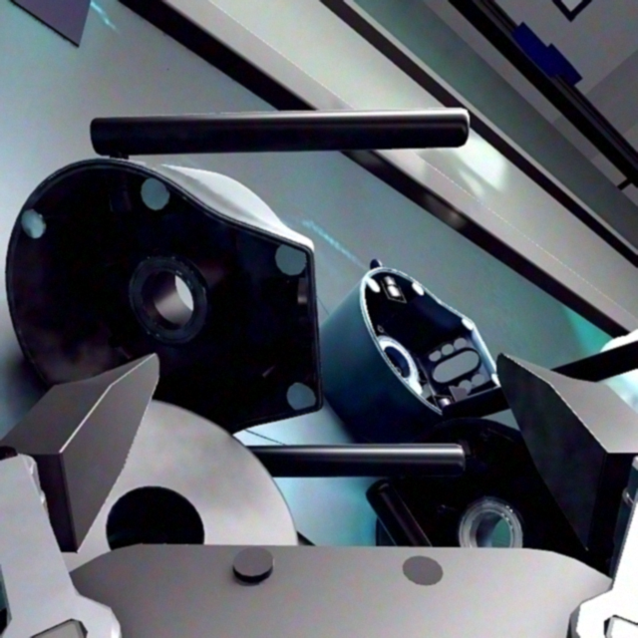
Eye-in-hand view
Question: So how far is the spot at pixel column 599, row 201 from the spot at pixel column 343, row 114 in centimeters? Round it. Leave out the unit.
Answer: 187

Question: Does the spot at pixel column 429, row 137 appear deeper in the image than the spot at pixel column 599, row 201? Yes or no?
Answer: No

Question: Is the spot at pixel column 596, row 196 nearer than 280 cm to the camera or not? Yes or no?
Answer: Yes

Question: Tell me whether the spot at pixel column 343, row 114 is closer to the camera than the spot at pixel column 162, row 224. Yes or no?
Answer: Yes

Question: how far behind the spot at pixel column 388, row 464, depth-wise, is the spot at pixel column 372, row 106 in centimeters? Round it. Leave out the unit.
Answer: 59

